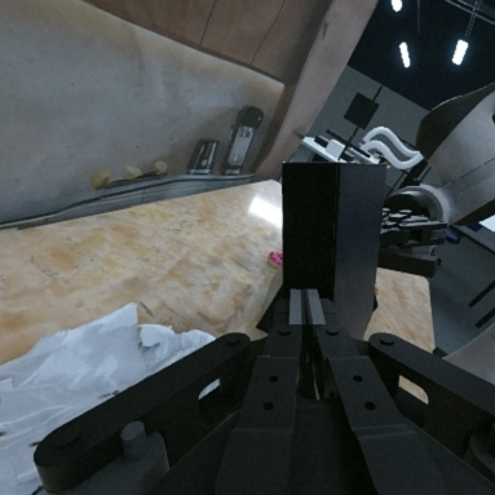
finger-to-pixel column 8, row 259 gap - 44.5 centimetres
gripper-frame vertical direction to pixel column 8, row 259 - down
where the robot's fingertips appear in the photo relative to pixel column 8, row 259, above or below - below
